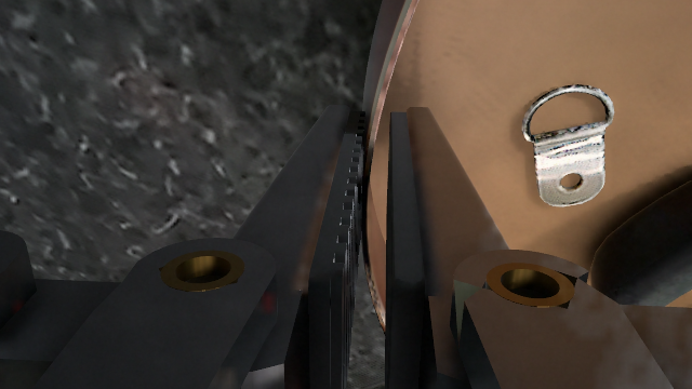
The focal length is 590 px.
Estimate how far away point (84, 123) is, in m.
0.163
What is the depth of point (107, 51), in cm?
14.9
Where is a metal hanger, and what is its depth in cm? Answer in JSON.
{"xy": [587, 163], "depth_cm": 12.7}
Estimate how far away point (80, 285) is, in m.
0.049
